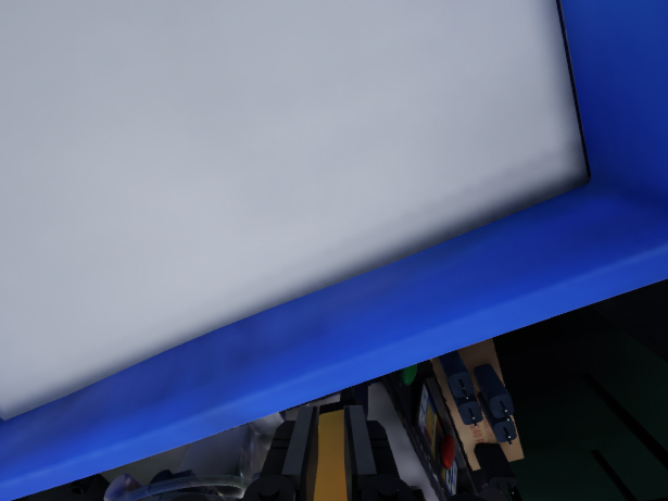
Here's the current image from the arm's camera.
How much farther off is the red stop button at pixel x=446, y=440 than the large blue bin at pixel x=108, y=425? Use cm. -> 17.0 cm
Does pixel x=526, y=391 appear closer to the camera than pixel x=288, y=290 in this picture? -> no
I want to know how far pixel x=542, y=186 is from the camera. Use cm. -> 20.0 cm
